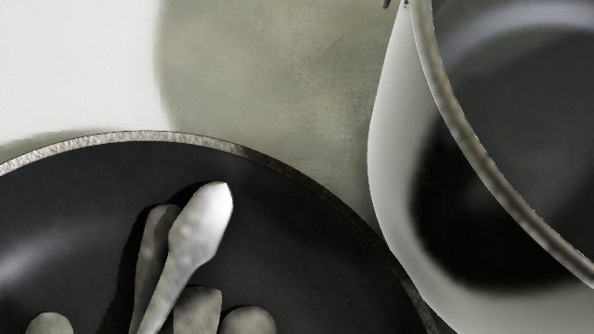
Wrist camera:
Prompt: Can you tell me whether the silver utensil near (198, 218) or pixel (324, 55) is closer to the camera?
Response: the silver utensil near (198, 218)

Prompt: Work out how far pixel (70, 174) is from the camera's viewpoint.
Response: approx. 0.256 metres

Prompt: Identify the one closer to the camera: pixel (47, 303) or pixel (217, 1).
Response: pixel (47, 303)

Prompt: Tell me: pixel (216, 29) or pixel (65, 279), which is nearer the camera?
Response: pixel (65, 279)

Prompt: Checking: how far is pixel (159, 19) from my camera right now?
Response: approx. 0.313 metres

Prompt: Estimate the distance that separates pixel (217, 1) and the silver utensil near (198, 218).
Response: approx. 0.114 metres

